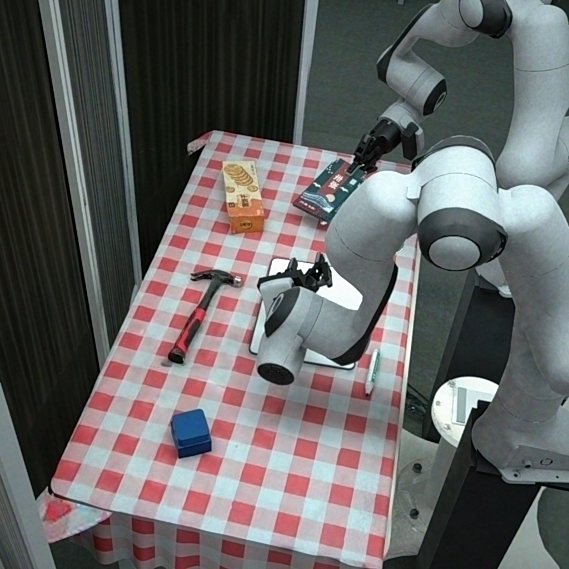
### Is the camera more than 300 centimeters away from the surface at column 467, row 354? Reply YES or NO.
NO

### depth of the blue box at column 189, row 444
about 145 centimeters

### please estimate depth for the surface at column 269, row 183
about 208 centimeters

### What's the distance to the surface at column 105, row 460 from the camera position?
about 146 centimeters

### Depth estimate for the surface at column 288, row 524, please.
about 139 centimeters

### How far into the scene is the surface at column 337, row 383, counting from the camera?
about 162 centimeters

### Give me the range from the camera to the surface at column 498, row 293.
about 184 centimeters

